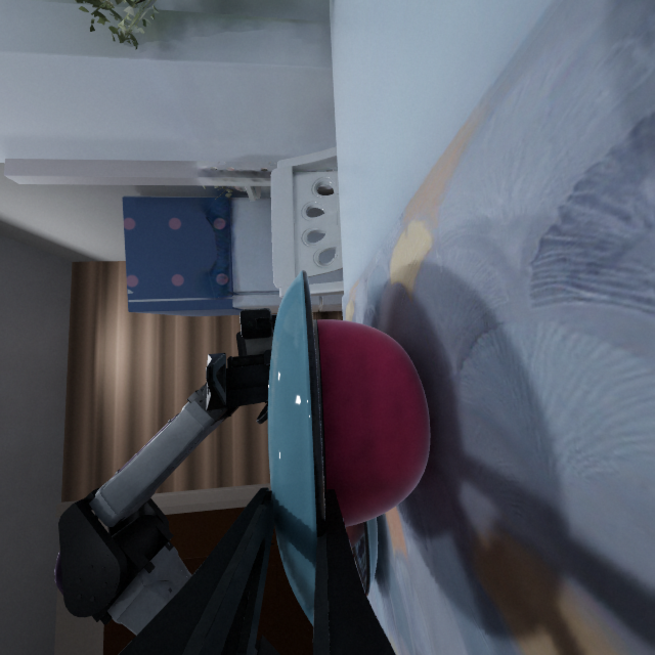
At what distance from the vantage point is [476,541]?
0.083m

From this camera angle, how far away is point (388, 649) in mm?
34

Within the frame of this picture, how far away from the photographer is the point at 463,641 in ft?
0.305

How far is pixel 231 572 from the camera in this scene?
0.045 meters

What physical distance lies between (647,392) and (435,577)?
146mm

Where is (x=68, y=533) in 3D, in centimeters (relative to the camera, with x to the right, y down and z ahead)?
(-33.2, 26.4, 26.4)

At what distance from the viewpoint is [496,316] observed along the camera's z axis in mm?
70

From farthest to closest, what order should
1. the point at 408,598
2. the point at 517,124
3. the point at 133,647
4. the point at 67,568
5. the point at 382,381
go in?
the point at 67,568, the point at 408,598, the point at 382,381, the point at 517,124, the point at 133,647

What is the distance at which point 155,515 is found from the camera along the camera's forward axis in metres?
0.338

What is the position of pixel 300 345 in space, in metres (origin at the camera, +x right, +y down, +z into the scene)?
(-0.009, 0.006, 0.070)

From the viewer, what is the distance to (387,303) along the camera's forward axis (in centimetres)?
17.0

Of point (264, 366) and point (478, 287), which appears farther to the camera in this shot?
point (264, 366)

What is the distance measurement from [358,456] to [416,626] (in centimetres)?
16.6

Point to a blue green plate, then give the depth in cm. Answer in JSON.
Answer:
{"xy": [294, 429], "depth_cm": 6.2}

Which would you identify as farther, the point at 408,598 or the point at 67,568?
the point at 67,568

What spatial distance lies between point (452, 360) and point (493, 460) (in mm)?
38

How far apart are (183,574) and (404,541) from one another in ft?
1.194

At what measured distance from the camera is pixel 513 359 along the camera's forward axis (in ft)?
0.212
